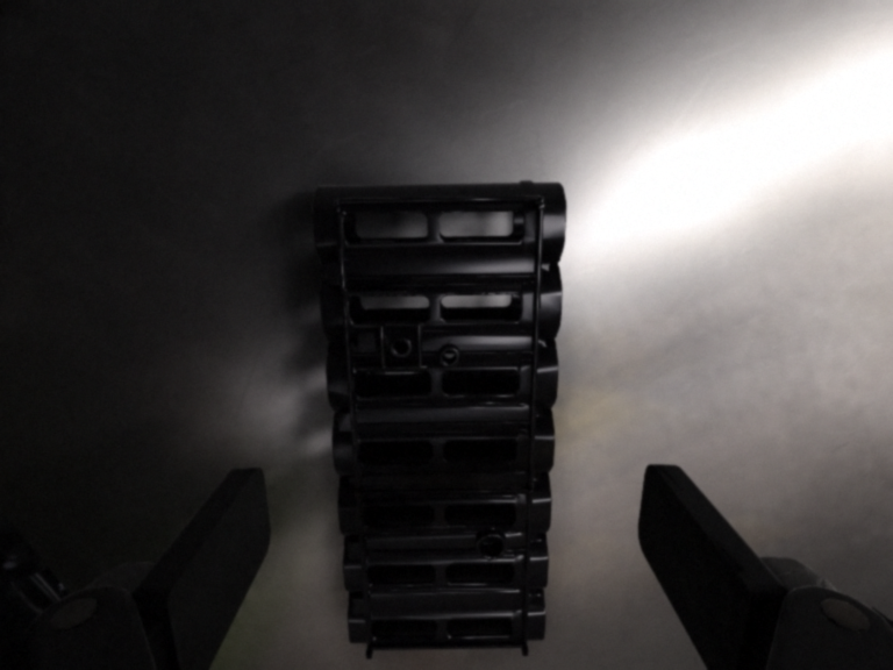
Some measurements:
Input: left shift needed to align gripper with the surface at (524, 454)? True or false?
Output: False.
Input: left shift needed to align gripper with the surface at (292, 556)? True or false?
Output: True.
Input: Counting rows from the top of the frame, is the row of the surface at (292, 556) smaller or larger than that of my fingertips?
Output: Larger.
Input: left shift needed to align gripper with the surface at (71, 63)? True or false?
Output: True.
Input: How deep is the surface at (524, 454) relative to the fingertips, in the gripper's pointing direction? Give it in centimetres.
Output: 1.7 cm.
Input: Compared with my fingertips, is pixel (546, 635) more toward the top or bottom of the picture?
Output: Bottom.
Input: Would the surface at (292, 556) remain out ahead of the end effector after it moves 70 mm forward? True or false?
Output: False.
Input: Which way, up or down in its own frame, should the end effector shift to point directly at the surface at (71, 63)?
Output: Up.
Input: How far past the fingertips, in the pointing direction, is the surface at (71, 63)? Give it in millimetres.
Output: 38 mm.
